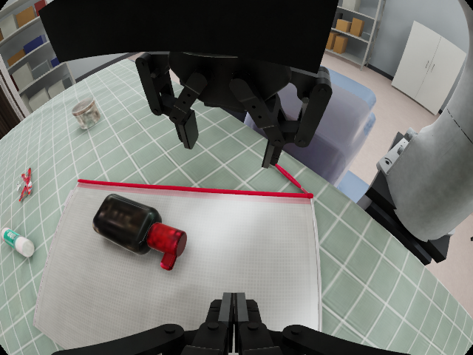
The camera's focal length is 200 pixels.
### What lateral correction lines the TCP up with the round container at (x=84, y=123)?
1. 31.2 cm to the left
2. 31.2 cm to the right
1.

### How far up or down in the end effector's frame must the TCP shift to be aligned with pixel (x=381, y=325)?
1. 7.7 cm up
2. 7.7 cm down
2.

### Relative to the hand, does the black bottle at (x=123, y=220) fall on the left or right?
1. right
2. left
2.

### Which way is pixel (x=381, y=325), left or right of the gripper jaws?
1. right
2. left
1.

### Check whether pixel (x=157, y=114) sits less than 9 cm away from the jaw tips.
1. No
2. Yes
1.

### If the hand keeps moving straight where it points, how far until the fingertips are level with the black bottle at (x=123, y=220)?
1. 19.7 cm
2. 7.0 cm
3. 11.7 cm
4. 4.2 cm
2.

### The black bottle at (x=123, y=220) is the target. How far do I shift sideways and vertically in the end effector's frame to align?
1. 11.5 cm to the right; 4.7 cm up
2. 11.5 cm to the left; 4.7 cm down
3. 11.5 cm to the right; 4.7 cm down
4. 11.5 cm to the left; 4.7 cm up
4.

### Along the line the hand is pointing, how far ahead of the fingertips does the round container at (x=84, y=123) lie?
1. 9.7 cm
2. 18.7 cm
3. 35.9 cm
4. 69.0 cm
2.

